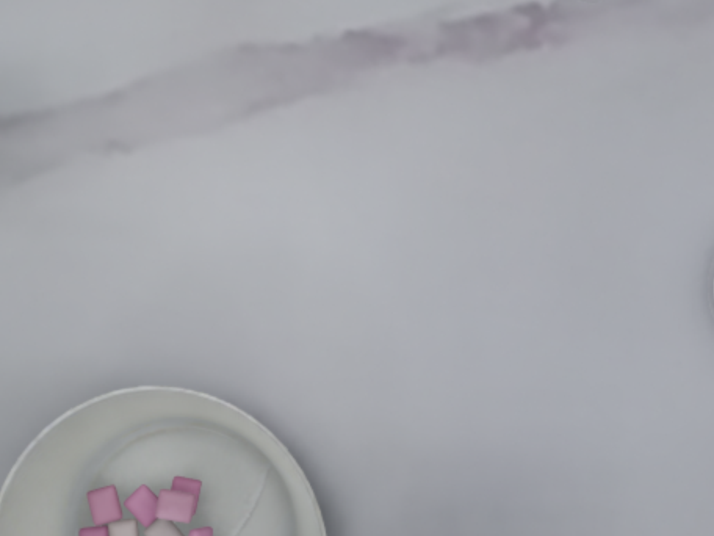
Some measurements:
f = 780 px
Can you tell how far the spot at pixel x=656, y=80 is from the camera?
342 millimeters, roughly.
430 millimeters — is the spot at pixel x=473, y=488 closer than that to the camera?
yes
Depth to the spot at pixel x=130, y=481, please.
Its depth is about 312 millimeters.
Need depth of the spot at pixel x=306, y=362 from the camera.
I'd estimate 323 millimeters.
